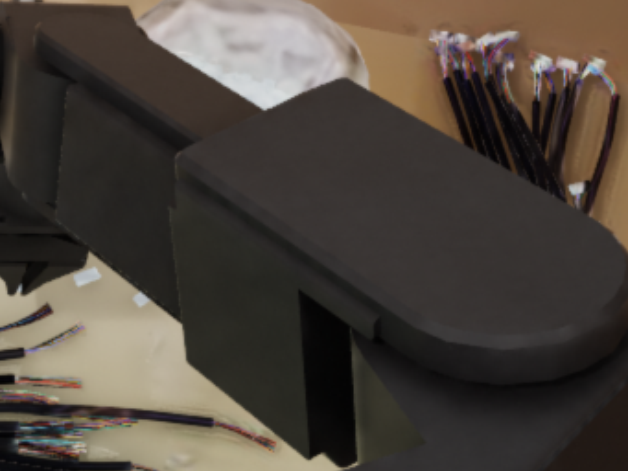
Question: Range to the point at <501, 251>? Reply in plain English.
Answer: I'd estimate 60.8 centimetres.

Question: Range to the point at <418, 155>? Reply in plain English.
Answer: I'd estimate 65.6 centimetres.

Question: Range to the point at <207, 120>? Reply in plain English.
Answer: I'd estimate 72.4 centimetres.

